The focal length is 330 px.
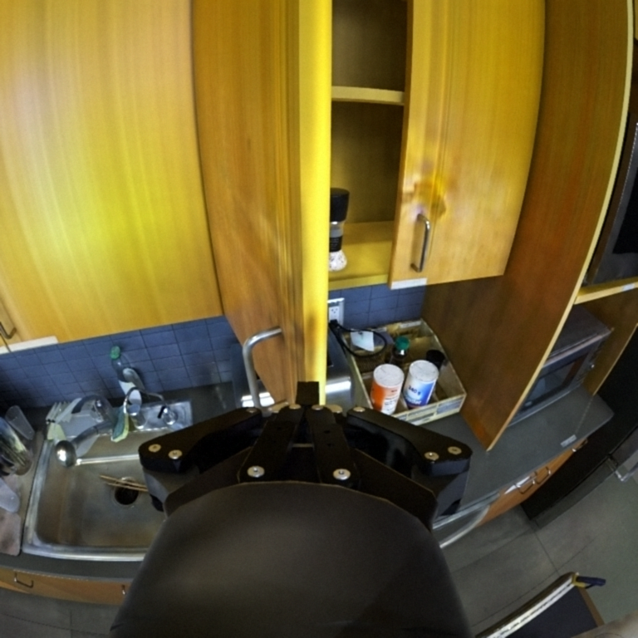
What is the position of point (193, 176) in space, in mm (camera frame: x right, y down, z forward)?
(-171, -193, 400)

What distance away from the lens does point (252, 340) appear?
26.7 centimetres

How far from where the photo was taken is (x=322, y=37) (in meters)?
0.12

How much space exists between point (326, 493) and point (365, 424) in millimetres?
81

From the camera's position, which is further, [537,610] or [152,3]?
[537,610]

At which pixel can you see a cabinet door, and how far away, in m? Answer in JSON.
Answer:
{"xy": [473, 178], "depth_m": 0.511}

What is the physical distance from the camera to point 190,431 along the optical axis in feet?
0.40

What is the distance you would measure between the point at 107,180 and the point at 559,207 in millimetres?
749

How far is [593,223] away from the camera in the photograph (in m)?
0.42

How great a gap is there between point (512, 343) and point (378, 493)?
0.74 m

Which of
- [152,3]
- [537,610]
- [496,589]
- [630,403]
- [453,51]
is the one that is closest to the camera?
[152,3]

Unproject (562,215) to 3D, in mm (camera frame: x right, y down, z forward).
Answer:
(454, -193, 481)

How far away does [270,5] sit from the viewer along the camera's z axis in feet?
0.42

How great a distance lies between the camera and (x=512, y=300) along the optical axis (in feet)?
2.18

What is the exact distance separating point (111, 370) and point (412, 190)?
958mm

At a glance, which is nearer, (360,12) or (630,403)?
(360,12)

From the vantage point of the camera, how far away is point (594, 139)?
1.186ft

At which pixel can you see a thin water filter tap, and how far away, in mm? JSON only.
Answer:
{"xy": [165, 409], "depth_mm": 865}

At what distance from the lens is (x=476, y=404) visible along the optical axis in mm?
847
